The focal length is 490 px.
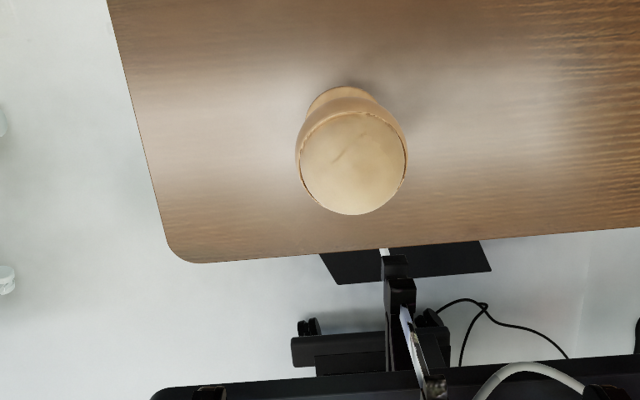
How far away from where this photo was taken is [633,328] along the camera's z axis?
3.949ft

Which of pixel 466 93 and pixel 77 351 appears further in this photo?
pixel 77 351

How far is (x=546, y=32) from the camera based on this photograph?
9.31 inches

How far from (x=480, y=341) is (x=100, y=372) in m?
0.951

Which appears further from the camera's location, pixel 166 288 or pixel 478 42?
pixel 166 288

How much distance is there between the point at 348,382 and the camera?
0.309 m

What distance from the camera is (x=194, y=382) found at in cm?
125.5

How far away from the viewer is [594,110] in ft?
0.830

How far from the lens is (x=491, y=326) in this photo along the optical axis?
119.4 centimetres

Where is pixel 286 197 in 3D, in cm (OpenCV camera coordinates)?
(-1.9, -0.2, 27.1)

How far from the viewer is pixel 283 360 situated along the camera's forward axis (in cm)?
122.9

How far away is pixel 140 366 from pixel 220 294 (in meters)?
0.305

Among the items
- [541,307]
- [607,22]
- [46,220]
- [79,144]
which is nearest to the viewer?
[607,22]

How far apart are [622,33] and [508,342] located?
1115mm

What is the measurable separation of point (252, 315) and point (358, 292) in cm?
25.8

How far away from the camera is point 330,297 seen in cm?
115.2

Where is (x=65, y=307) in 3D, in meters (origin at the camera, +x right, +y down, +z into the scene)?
(-0.596, 0.253, 1.153)

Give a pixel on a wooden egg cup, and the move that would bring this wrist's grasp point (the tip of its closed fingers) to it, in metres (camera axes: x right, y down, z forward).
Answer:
(357, 98), offset (-0.005, -0.090, 0.072)
